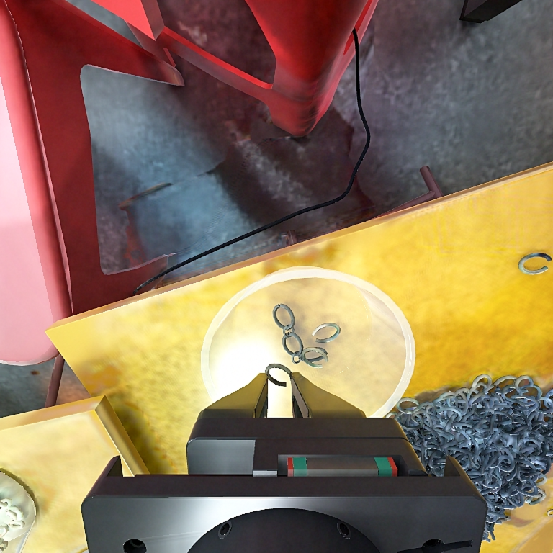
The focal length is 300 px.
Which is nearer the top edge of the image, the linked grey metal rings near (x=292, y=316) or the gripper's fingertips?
the linked grey metal rings near (x=292, y=316)
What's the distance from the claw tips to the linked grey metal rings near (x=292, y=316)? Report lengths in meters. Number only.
0.040
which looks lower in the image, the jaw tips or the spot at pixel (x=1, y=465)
the spot at pixel (x=1, y=465)
